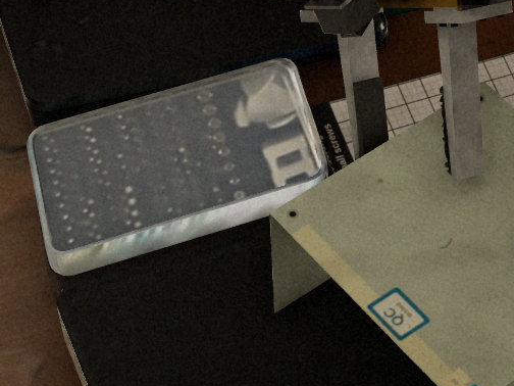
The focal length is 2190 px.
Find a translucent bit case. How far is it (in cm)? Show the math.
Position in the image: (227, 170)
Edges: (37, 206), (314, 123)
Size in the image = sqrt((314 - 37)^2 + (206 - 123)^2) = 289 px
Physical size ≈ 16.7 cm
Depth = focal length * physical size / size in the image = 2190 * 16.7 / 289 = 126.6 cm
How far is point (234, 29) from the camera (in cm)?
135.4
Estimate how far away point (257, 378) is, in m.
1.175
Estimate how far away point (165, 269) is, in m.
1.221
